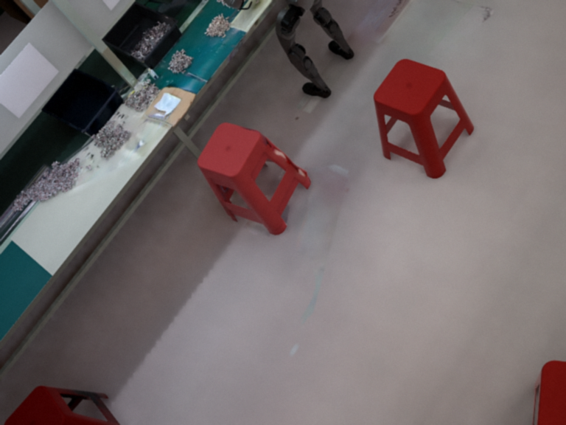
Input: distance the surface at (74,35) and the red plastic stool at (281,209)
Measure in feet. A rough figure will do. Number only.
Output: 5
Input: Please estimate how far the surface at (425,124) lies from the black bin at (70,105). Measure in feet. A rough figure will do. Number only.
Output: 6
Input: Along the viewing direction, how far away is the black bin at (70,105) in feet? A rough figure will do. Number only.
Output: 12
Input: What depth does the camera see the red plastic stool at (281,209) at in feet? A rough figure will do. Number only.
Output: 12
Input: Let me know the depth of the surface at (462,113). Measure in feet. A rough figure will do. Number only.
Output: 11
Input: Next: the surface at (66,25) or the black plastic crate at (137,43), which is closer to the camera?
Output: surface at (66,25)
Input: The surface at (231,155) — depth in feet? A rough figure will do. Number only.
Output: 11
Input: Estimate how far from the lens the surface at (74,35) is. Measure in feet. A rough figure will do. Number only.
Output: 10
